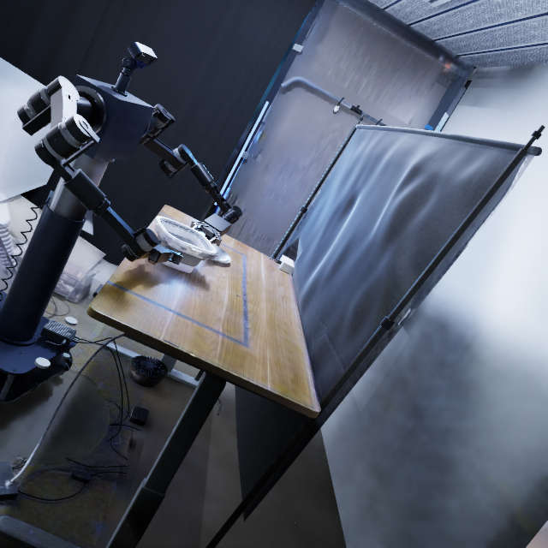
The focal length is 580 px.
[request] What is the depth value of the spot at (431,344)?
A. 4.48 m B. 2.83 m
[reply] B
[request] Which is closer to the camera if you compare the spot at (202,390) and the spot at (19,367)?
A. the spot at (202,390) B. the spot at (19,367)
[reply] A
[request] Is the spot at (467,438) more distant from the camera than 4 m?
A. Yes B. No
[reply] B
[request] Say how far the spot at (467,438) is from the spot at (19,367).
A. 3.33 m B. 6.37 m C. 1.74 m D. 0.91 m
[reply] C
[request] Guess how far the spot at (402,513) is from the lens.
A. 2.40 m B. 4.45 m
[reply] A
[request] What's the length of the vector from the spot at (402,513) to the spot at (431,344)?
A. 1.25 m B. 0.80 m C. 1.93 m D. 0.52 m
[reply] B
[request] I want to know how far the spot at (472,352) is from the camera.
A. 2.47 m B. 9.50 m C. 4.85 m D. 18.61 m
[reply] A
